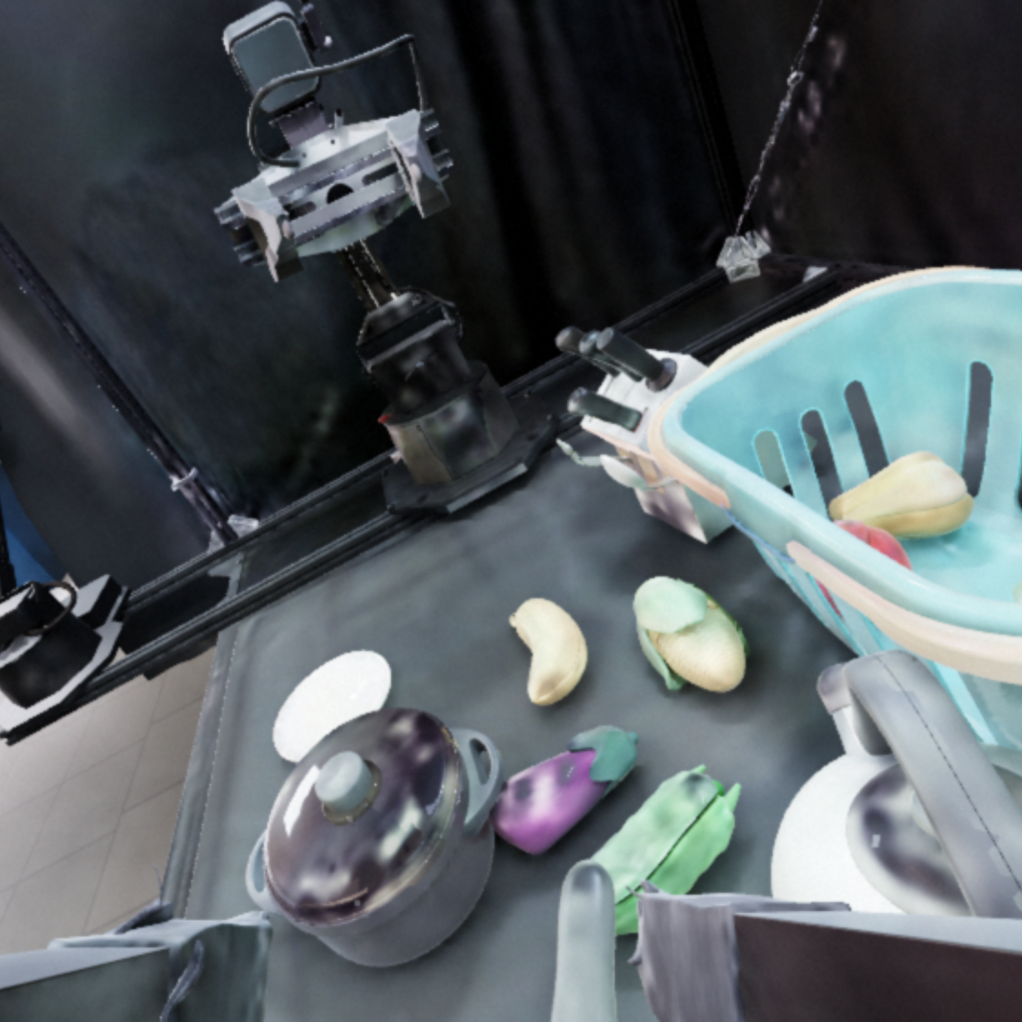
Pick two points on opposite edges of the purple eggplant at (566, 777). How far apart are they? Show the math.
Physical span ≈ 8.0 cm
Edge pixels: (502, 837), (620, 729)
Span in the image = √((620 - 502)² + (837 - 729)²) = 160 px
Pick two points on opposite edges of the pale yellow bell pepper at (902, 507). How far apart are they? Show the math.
Physical span ≈ 4.2 cm
Edge pixels: (880, 471), (922, 538)
Span in the image = √((922 - 880)² + (538 - 471)²) = 79 px
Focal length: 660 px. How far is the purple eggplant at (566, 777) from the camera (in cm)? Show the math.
Distance from the camera = focal length × physical span / span in the image = 660 × 8.0 / 160 = 33.0 cm
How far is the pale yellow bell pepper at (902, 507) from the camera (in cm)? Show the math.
Distance from the camera = focal length × physical span / span in the image = 660 × 4.2 / 79 = 35.1 cm
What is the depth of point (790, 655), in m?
0.363
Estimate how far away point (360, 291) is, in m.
0.720
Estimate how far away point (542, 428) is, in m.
0.672
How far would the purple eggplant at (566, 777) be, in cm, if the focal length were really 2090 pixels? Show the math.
Distance from the camera = focal length × physical span / span in the image = 2090 × 8.0 / 160 = 104.5 cm
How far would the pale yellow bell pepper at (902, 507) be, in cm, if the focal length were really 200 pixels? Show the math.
Distance from the camera = focal length × physical span / span in the image = 200 × 4.2 / 79 = 10.6 cm
